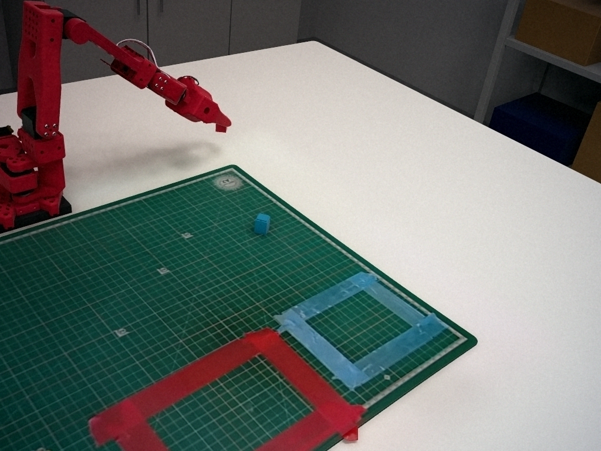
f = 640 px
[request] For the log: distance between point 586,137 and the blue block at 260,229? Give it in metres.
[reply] 1.886
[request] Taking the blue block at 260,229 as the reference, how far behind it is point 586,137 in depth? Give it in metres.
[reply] 1.509
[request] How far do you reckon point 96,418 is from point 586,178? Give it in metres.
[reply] 0.862
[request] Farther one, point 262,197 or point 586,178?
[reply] point 586,178
